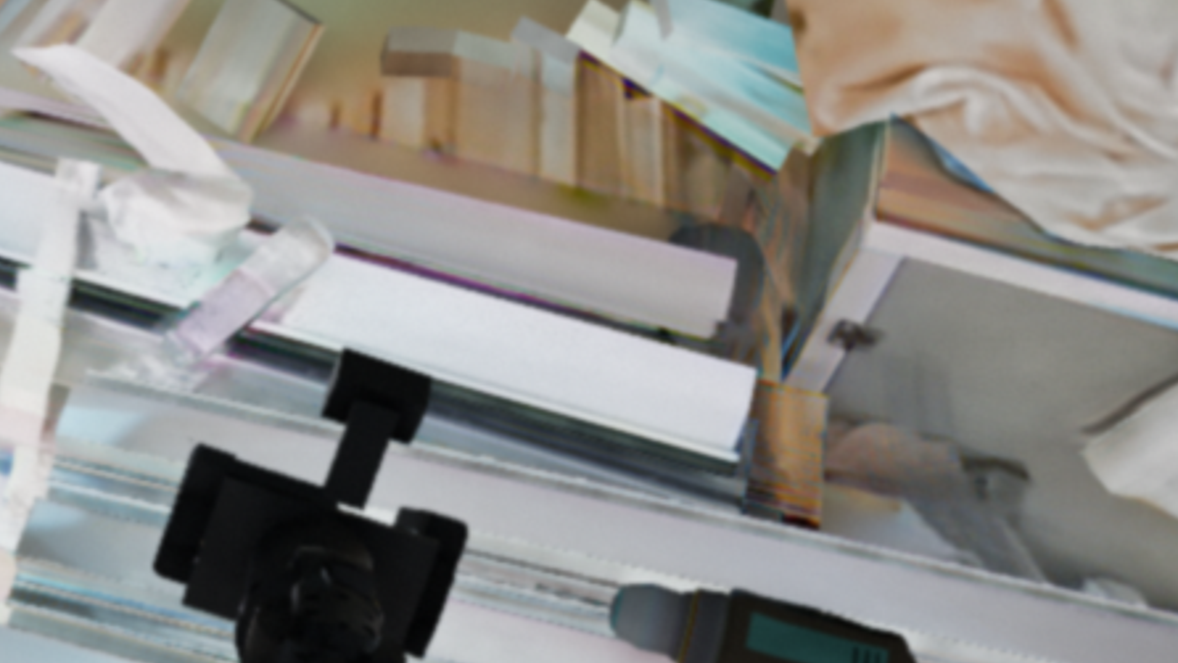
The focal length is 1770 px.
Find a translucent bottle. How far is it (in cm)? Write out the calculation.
Pixel: (289, 265)
Endpoints: (177, 350), (324, 228)
Size in the image = sqrt((324 - 177)^2 + (350 - 228)^2) = 191 px
True size ≈ 14.0 cm
Distance from the camera = focal length * true size / size in the image = 1770 * 14.0 / 191 = 129.7 cm
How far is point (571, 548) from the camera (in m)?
1.082
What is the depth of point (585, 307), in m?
1.410
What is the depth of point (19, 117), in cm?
147.8
